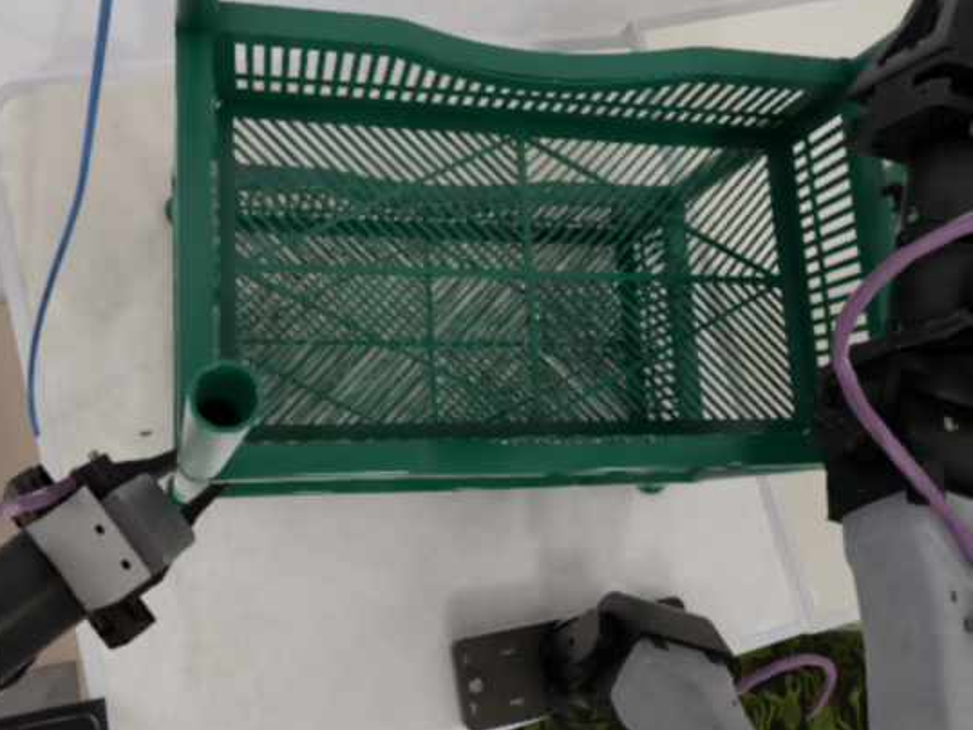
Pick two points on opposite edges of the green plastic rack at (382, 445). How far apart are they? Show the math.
Real span ~ 24.9 cm
Edge pixels: (528, 50), (531, 489)
Span in the image = sqrt((531 - 528)**2 + (489 - 50)**2) = 439 px
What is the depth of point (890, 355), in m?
0.43
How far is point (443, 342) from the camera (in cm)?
75.7
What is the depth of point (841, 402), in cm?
44.2
